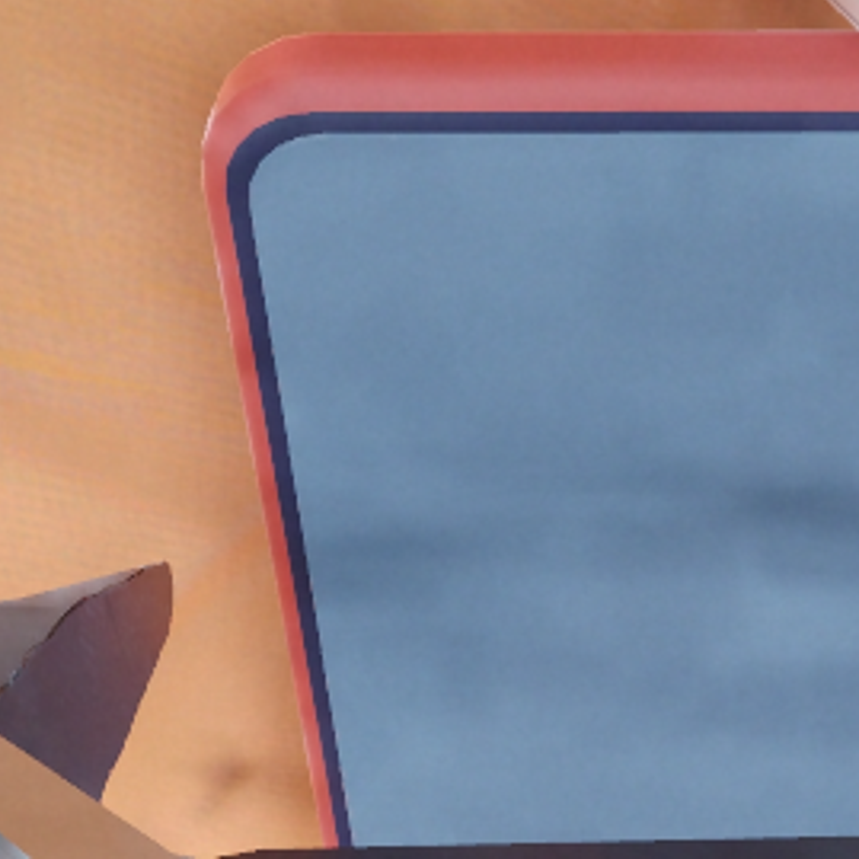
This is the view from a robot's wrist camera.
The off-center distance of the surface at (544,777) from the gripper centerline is 10mm to the left.
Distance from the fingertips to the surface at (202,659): 63mm.
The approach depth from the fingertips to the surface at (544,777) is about 8mm.
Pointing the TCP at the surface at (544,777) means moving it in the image down.
